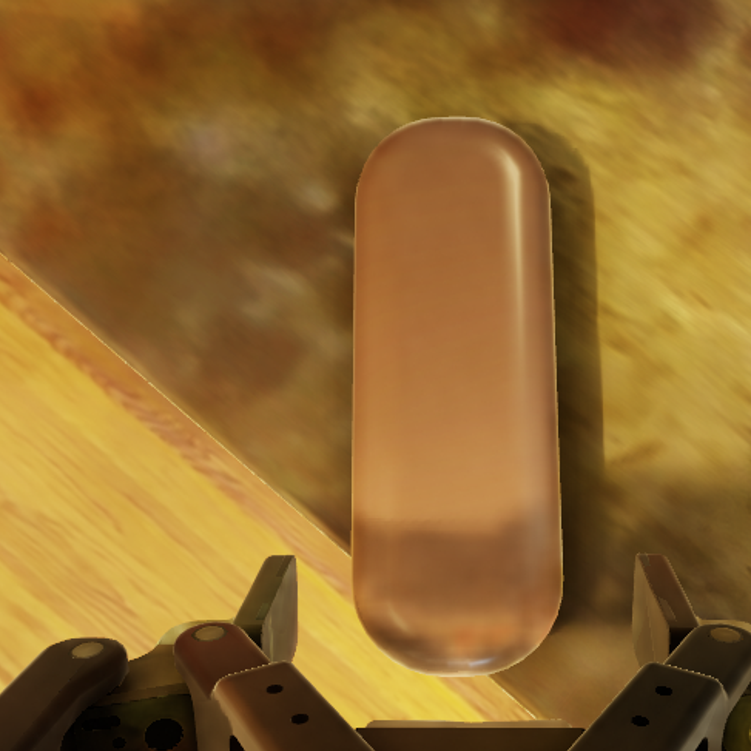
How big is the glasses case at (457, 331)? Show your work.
Real size: about 13.5 cm
Opposite edges: (457, 117), (457, 676)
Size in pixels = 676 - 117 = 559 px
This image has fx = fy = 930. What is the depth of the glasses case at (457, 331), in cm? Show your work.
Distance = focal length * real size / size in pixels = 930 * 13.5 / 559 = 22.5 cm
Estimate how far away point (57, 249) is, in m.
0.256
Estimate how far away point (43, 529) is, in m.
1.012
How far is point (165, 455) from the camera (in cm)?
102.8
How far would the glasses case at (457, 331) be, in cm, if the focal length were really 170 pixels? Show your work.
Distance = focal length * real size / size in pixels = 170 * 13.5 / 559 = 4.1 cm
